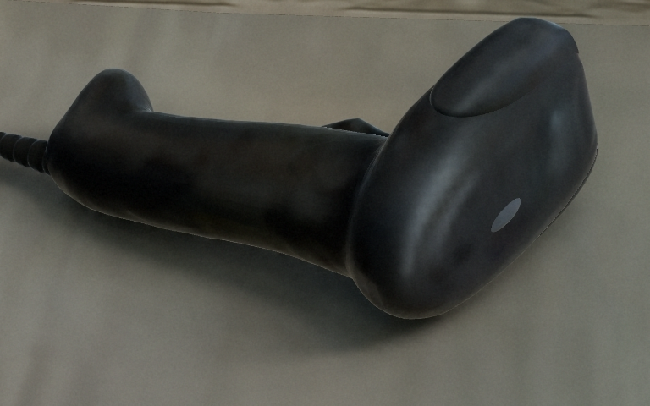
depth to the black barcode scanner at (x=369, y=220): 54 cm
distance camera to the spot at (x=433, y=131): 54 cm
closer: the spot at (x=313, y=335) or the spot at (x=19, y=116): The spot at (x=313, y=335)
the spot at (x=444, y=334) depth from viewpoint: 57 cm
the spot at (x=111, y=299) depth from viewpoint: 59 cm
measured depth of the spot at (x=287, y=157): 57 cm
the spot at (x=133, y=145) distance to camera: 59 cm
